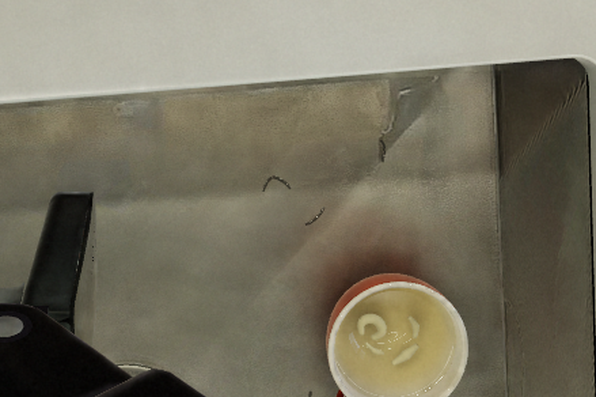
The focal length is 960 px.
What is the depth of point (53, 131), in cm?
66.8
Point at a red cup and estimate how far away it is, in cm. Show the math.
Pixel: (424, 359)
Opposite edges: (327, 354), (468, 343)
Size in the image = sqrt((468 - 327)**2 + (354 - 343)**2) = 141 px
True size ~ 9.2 cm
Depth = focal length * true size / size in the image = 960 * 9.2 / 141 = 62.6 cm
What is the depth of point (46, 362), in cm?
10.5
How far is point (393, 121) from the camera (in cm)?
67.5
